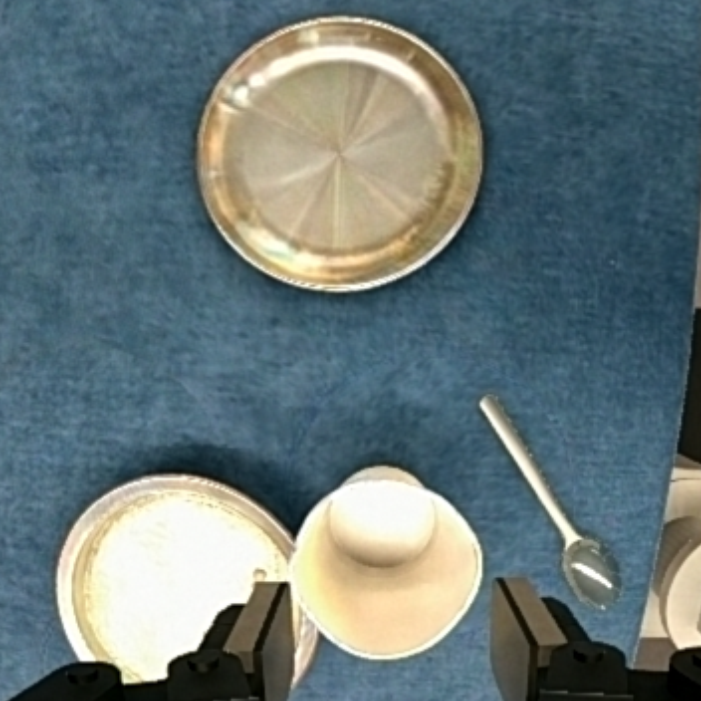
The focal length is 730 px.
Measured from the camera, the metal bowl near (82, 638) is 34 cm away.
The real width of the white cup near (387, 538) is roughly 8 cm.
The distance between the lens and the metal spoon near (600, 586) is 38 cm.
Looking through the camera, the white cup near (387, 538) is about 37 cm away.
